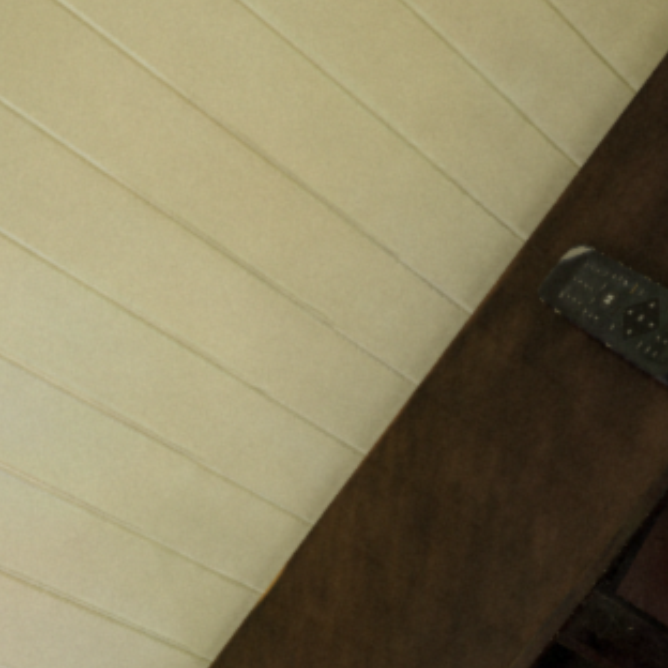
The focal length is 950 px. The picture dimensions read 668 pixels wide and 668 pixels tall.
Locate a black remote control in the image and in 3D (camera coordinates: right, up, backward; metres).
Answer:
(621,313), at (0.204, 0.015, -0.701)

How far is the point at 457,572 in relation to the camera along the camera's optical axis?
728 mm

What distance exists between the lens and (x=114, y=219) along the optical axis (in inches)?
29.00

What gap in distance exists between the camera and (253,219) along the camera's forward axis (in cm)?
78.3

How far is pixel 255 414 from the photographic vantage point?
0.85 m

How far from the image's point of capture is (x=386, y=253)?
0.84 meters

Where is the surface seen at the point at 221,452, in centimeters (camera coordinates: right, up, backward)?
(-10.2, -10.5, -84.6)

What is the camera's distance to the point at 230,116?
74.5cm

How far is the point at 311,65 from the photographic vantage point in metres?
0.76

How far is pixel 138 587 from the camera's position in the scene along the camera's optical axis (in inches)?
33.84
